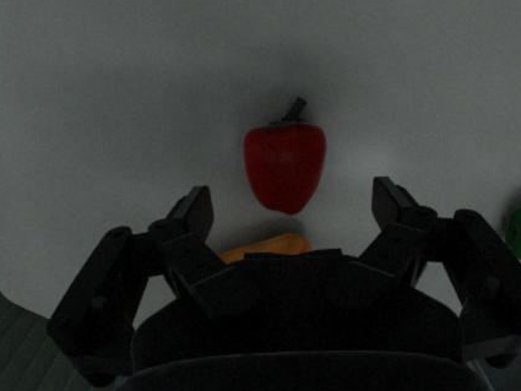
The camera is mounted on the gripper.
| depth at the red bell pepper at pixel (291, 162) | 7 inches |
